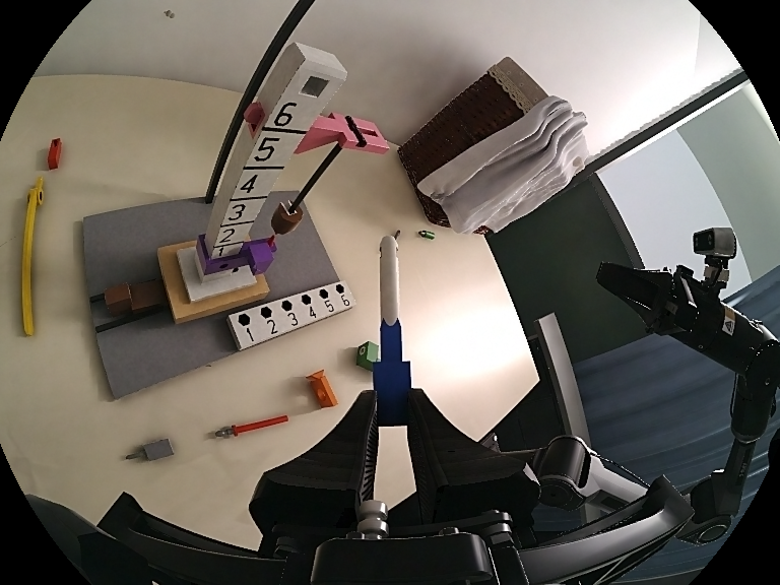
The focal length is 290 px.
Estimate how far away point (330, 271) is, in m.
0.372
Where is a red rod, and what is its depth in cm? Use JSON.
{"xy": [258, 425], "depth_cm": 23.8}
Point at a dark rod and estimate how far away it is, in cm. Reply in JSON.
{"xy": [318, 173], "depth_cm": 18.6}
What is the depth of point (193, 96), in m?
0.320
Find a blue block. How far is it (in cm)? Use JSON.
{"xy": [398, 383], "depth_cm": 11.6}
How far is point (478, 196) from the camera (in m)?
0.498
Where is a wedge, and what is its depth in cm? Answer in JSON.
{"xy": [121, 304], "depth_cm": 16.8}
